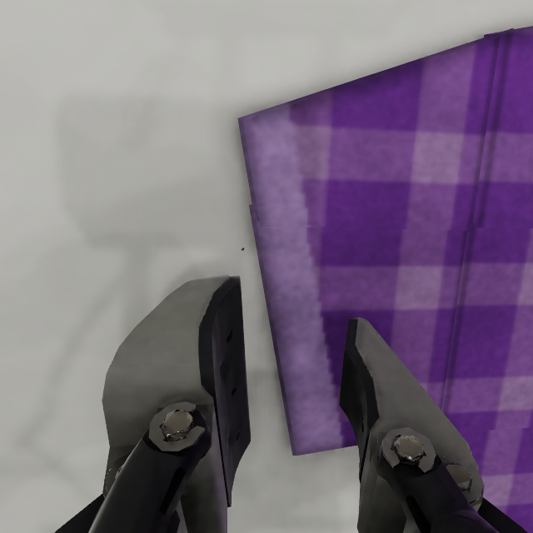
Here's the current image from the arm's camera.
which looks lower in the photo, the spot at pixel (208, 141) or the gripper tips the gripper tips
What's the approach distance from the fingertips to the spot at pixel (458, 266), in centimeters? 1.8
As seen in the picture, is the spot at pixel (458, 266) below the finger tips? no
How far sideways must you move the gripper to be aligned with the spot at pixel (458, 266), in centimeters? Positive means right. +5.1
